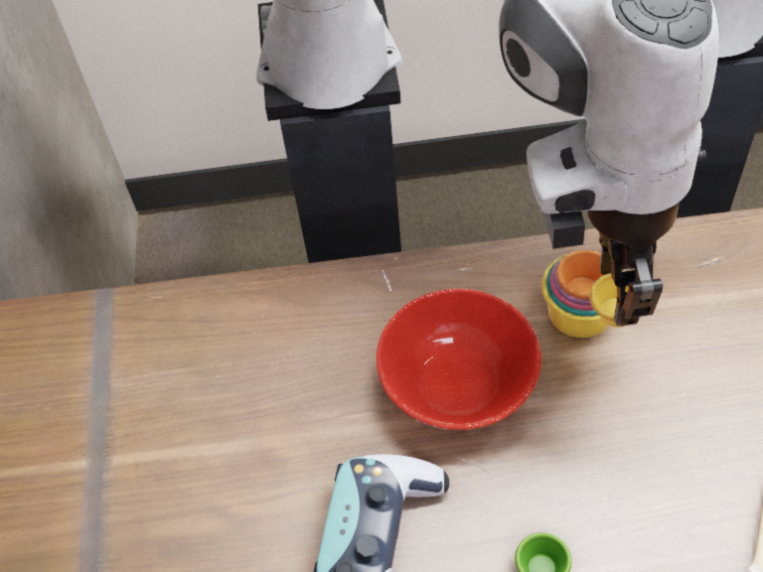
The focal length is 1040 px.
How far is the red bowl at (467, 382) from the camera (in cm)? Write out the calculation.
Physical span ≈ 16.3 cm
Edges: (376, 358), (541, 358)
Apparent span = 541 − 376 = 165 px
Distance from the camera = focal length × physical span / apparent span = 1040 × 16.3 / 165 = 102.7 cm
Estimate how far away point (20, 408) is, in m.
1.09
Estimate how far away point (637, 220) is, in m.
0.84
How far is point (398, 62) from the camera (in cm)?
132.7
